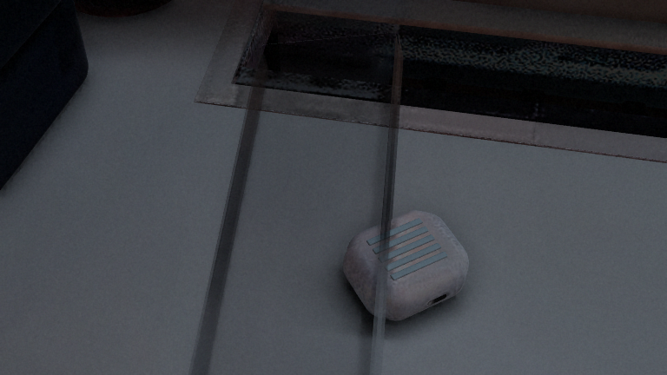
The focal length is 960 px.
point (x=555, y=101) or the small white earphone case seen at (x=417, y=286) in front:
small white earphone case seen at (x=417, y=286)
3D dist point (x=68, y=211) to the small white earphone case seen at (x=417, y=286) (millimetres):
169
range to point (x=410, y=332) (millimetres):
396
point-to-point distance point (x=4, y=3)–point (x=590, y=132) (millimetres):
279
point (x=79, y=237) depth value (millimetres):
431
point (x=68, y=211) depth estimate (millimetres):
442
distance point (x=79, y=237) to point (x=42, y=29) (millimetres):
104
